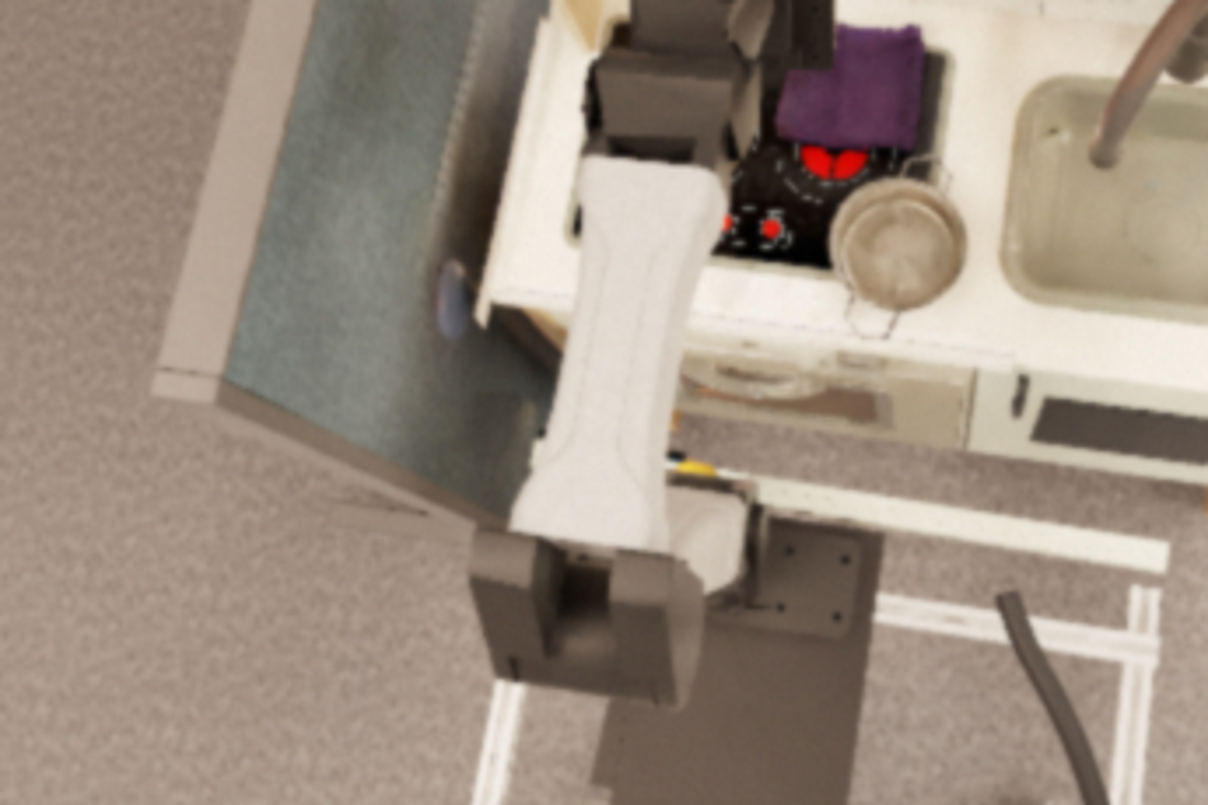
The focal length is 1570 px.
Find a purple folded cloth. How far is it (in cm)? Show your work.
Position in the image: (880, 57)
Edges: (785, 83), (920, 89)
Size in the image = √((920 - 785)² + (89 - 83)²) = 135 px
Real size ≈ 10.3 cm
Distance = focal length × real size / size in the image = 1570 × 10.3 / 135 = 119.8 cm
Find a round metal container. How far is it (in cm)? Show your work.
Position in the image: (880, 225)
Edges: (831, 262), (965, 230)
Size in the image = √((965 - 831)² + (262 - 230)²) = 138 px
Real size ≈ 10.1 cm
Distance = focal length × real size / size in the image = 1570 × 10.1 / 138 = 114.9 cm
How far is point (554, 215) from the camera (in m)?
1.210
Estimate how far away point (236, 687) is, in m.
1.787
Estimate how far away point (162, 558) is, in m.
1.838
